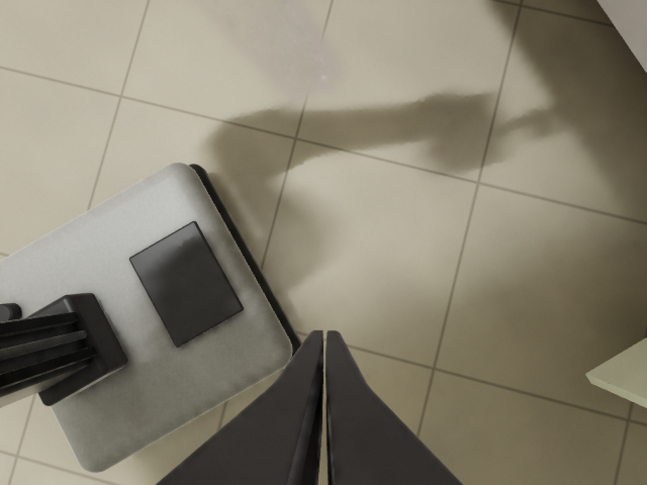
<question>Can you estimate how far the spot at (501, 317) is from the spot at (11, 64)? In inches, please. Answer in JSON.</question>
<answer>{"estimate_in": 53.4}</answer>
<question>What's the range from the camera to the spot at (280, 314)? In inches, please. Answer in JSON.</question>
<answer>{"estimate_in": 36.2}</answer>
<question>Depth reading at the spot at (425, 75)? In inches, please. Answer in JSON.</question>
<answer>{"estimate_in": 41.3}</answer>
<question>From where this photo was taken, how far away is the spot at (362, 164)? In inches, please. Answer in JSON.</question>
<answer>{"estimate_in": 41.0}</answer>
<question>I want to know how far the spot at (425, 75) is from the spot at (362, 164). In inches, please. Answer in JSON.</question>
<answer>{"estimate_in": 10.5}</answer>
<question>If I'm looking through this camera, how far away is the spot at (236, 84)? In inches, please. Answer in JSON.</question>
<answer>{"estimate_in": 41.9}</answer>
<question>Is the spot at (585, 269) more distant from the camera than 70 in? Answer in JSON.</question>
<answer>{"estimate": false}</answer>
